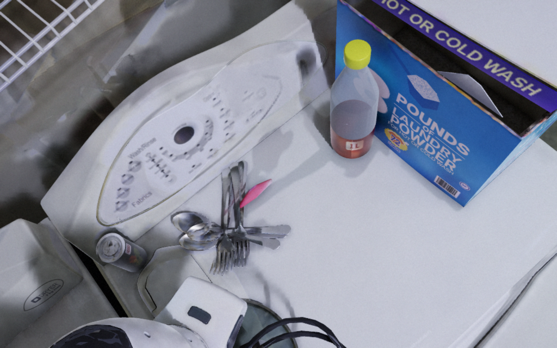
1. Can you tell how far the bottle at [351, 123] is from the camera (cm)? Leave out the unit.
61.4
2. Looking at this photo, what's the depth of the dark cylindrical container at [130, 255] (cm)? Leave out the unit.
64.9
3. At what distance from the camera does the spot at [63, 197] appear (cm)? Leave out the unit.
65.3
